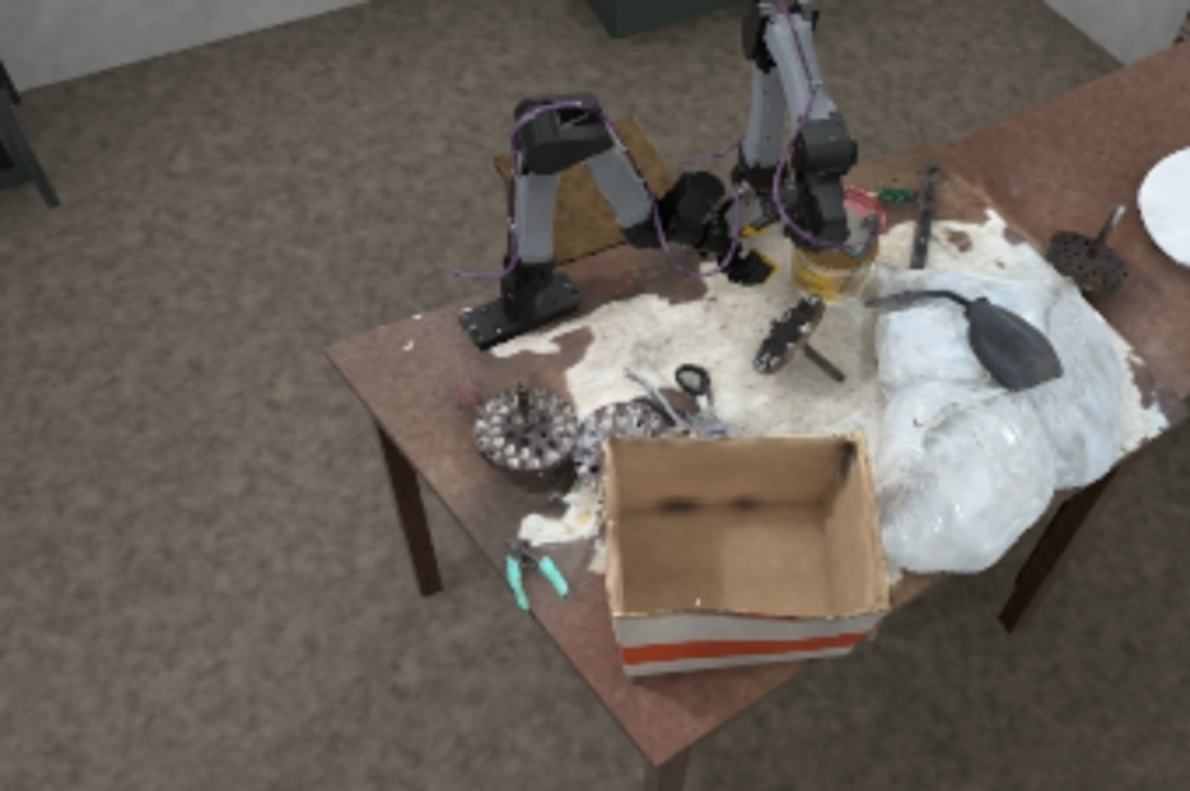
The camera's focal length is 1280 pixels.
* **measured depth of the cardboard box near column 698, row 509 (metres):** 1.96
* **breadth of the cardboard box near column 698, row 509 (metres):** 0.38
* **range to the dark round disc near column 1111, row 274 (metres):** 2.29
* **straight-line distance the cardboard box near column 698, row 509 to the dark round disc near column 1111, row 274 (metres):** 0.90
